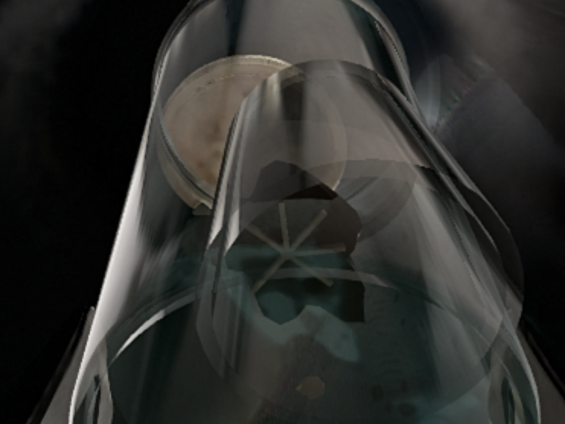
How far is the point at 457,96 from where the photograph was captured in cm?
27.5

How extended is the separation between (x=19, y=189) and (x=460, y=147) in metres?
0.197

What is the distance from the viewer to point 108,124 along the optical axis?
1.004 ft

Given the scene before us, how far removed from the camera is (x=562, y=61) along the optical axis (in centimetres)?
14.9

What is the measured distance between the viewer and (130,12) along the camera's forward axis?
0.275m

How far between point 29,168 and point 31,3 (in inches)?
3.86

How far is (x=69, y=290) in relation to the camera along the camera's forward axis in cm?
26.1

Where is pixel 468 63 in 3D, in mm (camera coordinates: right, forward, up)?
(76, 245, 61)

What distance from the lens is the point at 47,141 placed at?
10.24 inches

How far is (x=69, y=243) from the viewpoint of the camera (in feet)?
0.887

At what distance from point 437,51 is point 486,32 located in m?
0.087

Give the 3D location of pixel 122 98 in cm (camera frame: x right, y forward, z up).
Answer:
(-8.2, 29.8, 5.8)

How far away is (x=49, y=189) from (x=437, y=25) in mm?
187

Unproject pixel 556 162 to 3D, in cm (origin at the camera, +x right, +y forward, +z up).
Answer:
(9.1, 19.8, 1.6)

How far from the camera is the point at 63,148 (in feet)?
0.904

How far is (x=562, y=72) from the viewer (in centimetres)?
15.6
